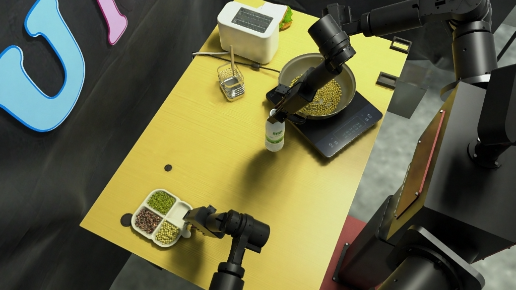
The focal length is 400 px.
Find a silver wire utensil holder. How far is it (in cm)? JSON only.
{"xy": [229, 80], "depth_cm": 152.5}
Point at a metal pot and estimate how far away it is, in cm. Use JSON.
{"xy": [348, 88], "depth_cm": 139.7}
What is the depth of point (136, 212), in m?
1.27
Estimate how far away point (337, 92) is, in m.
1.42
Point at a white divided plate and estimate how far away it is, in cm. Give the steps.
Location: (178, 211)
Endpoints: (152, 240), (179, 198)
Apparent size = sqrt((179 - 152)^2 + (240 - 198)^2) = 50 px
Physical size ≈ 15.2 cm
Distance = focal length * physical size / apparent size = 400 * 15.2 / 50 = 121.6 cm
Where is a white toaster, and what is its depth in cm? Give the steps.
Location: (237, 27)
Endpoints: (217, 21), (278, 42)
Apparent size = sqrt((278 - 217)^2 + (42 - 21)^2) = 65 px
Physical size ≈ 24.4 cm
Distance = focal length * physical size / apparent size = 400 * 24.4 / 65 = 150.2 cm
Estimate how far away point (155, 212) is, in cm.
126.9
